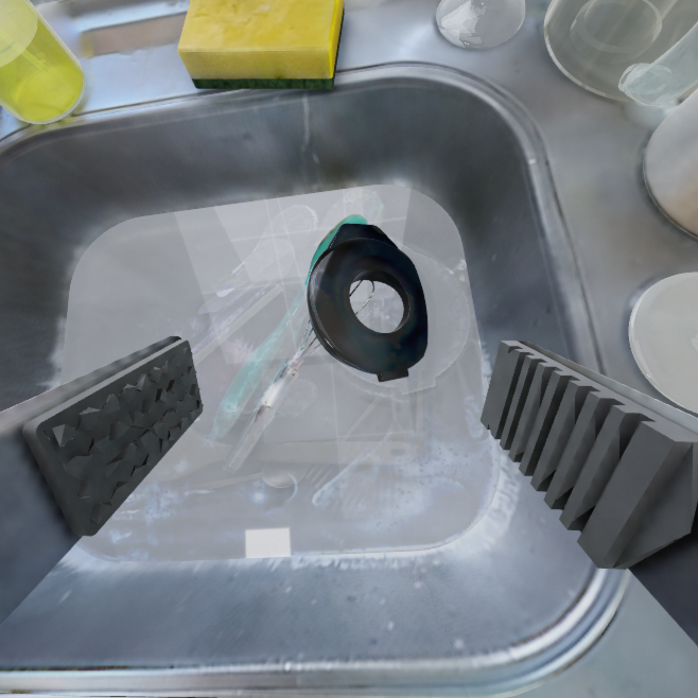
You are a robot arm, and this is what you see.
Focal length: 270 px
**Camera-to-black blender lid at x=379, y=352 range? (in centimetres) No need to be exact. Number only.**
21

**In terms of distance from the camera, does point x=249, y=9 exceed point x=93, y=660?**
yep

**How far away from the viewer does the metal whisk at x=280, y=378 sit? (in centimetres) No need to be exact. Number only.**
23

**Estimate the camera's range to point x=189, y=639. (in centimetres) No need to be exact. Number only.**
14

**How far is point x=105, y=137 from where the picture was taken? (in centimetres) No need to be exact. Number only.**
20

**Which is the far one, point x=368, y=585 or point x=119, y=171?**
point x=119, y=171

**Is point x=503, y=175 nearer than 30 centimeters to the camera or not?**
yep

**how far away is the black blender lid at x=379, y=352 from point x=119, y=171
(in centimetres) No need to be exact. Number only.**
28

